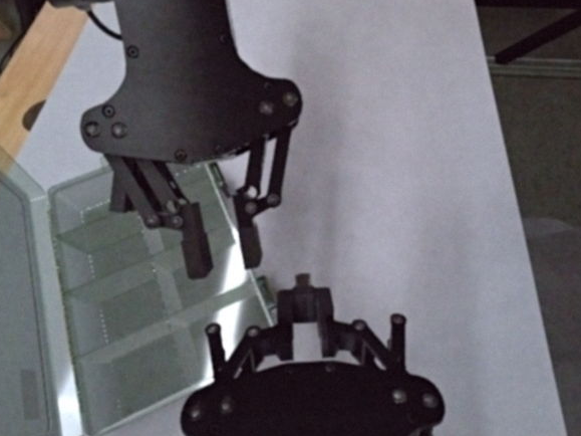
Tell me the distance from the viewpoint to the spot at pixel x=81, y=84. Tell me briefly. Estimated at 0.388 metres.
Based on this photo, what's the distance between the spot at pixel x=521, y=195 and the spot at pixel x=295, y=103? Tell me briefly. Approximately 1.173 metres.
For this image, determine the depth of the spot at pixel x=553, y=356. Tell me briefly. Close to 0.414 metres.
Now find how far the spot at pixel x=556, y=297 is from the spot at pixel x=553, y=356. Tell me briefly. Around 0.088 metres.
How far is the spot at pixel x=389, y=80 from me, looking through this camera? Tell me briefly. About 0.367 metres.
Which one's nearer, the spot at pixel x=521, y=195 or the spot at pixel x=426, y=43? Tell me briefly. The spot at pixel x=426, y=43, by the look of it.
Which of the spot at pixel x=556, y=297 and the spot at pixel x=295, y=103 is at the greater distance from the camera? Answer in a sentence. The spot at pixel x=556, y=297 is further.
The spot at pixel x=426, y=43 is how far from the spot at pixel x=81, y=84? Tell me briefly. Just about 0.407 metres.
